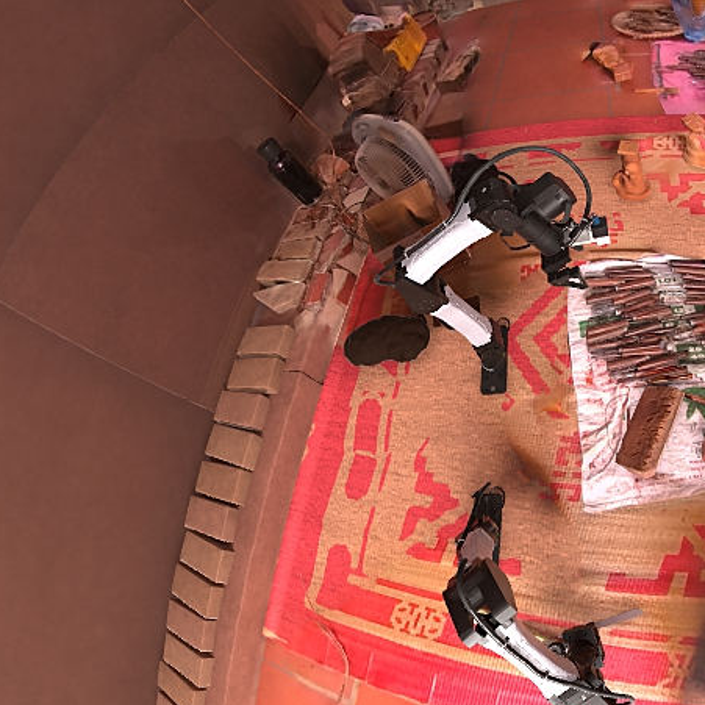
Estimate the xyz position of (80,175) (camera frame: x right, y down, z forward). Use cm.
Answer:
(-79.7, -51.0, 106.5)

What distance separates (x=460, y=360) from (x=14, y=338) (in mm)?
1222

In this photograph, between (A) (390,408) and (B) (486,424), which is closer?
(B) (486,424)

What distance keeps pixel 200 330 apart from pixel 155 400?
0.905ft

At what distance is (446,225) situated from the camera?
0.74 metres

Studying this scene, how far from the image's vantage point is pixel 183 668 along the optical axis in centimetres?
107.6

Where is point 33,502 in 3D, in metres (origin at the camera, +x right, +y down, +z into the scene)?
(-0.887, 0.362, 0.959)

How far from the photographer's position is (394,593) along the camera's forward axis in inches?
39.76

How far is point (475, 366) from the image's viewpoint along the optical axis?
3.838 feet

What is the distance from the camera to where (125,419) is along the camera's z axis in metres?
1.22

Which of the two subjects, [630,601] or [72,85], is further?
[72,85]

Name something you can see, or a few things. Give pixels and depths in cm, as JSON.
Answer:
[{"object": "white sack sheet", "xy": [604, 391], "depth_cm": 93.0}, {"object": "brown block", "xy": [651, 449], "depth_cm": 75.5}]

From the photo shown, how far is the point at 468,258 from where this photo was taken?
4.408ft

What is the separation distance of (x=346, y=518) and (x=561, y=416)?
64.8 centimetres

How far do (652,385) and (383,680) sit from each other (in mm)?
1000

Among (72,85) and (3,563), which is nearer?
(3,563)

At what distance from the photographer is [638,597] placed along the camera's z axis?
2.250ft

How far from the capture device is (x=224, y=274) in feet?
4.96
